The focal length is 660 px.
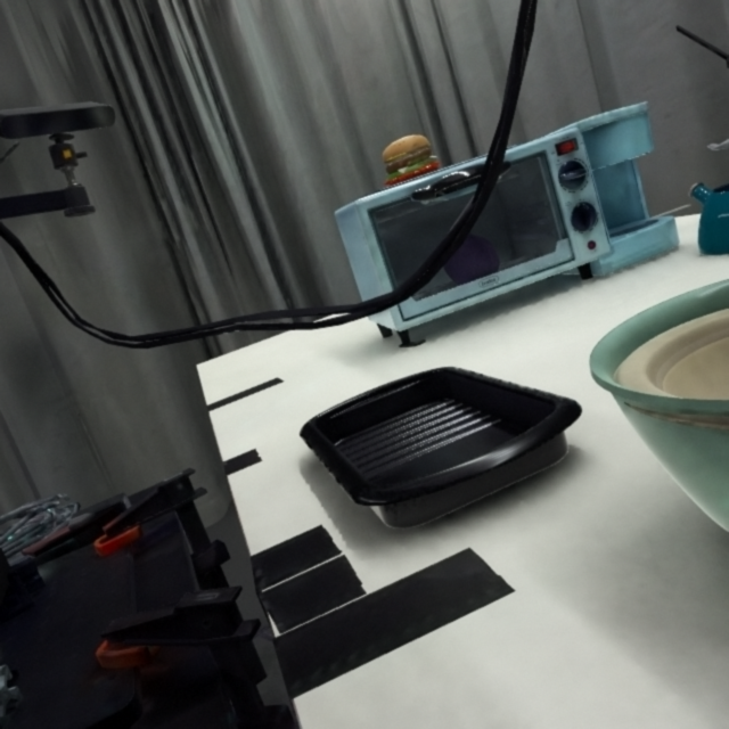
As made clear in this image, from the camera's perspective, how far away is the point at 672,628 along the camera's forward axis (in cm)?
24.2

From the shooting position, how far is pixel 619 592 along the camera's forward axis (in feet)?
0.888

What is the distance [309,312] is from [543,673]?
0.709 feet

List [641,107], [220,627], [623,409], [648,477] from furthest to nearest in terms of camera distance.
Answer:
[641,107] → [220,627] → [648,477] → [623,409]

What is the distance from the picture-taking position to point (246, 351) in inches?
54.51

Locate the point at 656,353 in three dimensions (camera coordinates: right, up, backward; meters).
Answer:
(0.130, 0.005, -0.294)

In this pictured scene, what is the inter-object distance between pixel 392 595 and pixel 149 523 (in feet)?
1.391

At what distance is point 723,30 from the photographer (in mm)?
1256

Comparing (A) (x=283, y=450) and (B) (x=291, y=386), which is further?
(B) (x=291, y=386)

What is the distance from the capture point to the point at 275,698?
4.936 feet

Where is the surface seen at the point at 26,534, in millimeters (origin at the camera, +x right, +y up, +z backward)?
(-350, -176, -684)

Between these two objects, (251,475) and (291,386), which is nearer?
(251,475)

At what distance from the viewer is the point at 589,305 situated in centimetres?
77.2

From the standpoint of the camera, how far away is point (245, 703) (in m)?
0.396

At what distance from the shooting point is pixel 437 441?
1.641 feet

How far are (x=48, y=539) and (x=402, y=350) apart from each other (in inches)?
18.43

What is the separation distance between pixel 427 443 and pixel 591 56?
4.672 ft
